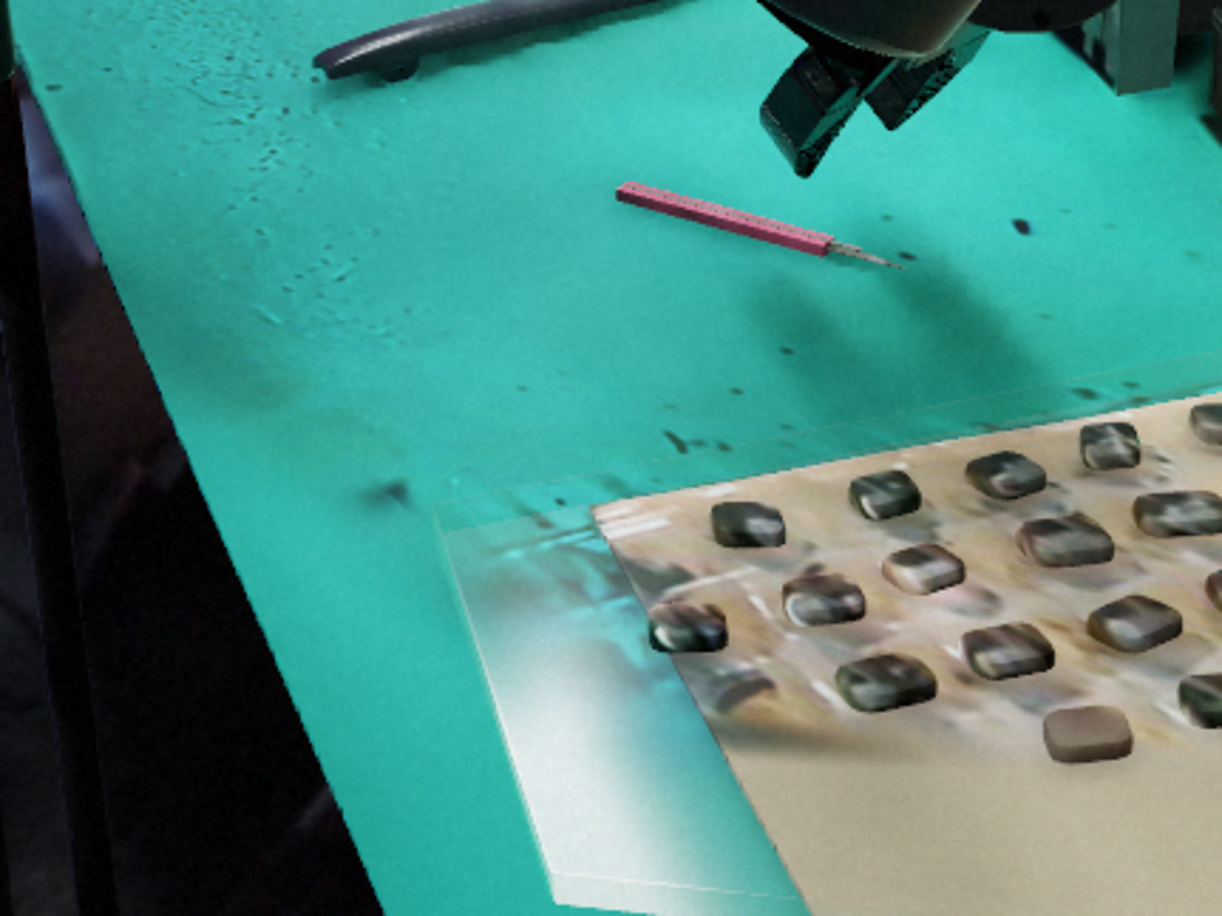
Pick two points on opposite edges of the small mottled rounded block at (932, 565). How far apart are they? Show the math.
True size ≈ 2.8 cm
Opposite edges: (887, 581), (958, 557)
Size in pixels = √((958 - 887)² + (581 - 557)²) = 75 px
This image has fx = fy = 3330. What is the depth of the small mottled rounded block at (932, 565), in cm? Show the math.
Distance = focal length × true size / size in pixels = 3330 × 2.8 / 75 = 124.3 cm
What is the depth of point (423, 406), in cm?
135.6
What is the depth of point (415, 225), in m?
1.497
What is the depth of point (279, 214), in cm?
150.6
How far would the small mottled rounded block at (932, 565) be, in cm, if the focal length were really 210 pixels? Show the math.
Distance = focal length × true size / size in pixels = 210 × 2.8 / 75 = 7.8 cm
